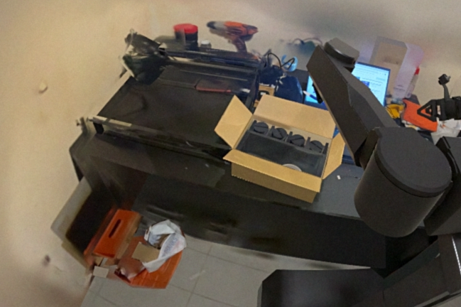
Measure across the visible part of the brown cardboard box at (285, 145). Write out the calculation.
True size ≈ 37.9 cm
Opposite edges: (218, 122), (340, 164)
Size in the image = sqrt((340 - 218)^2 + (164 - 122)^2) = 129 px
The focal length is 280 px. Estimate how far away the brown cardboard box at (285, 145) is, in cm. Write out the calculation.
Distance from the camera = focal length * true size / size in the image = 280 * 37.9 / 129 = 82.3 cm
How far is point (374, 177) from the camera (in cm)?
33.0
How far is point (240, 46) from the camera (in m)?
1.382
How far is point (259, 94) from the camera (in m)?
1.173
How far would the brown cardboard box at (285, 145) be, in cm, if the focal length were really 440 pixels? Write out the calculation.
Distance from the camera = focal length * true size / size in the image = 440 * 37.9 / 129 = 129.3 cm
